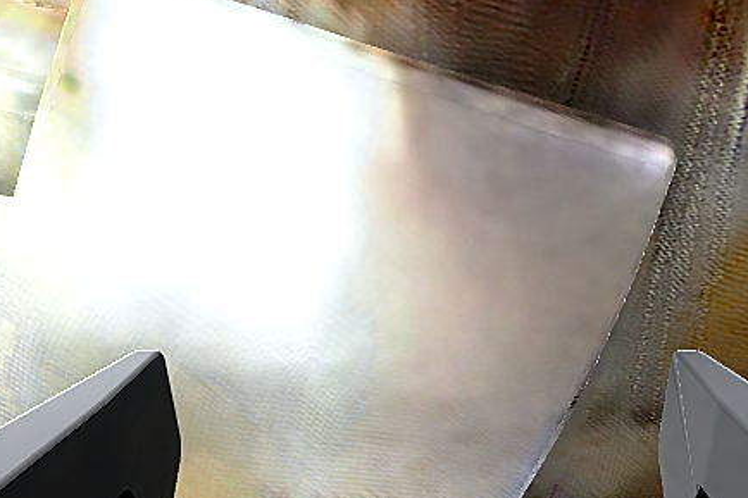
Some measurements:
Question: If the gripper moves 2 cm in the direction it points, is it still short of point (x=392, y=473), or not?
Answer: Yes

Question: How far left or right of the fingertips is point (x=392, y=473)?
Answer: 0.6 cm to the left, more or less.

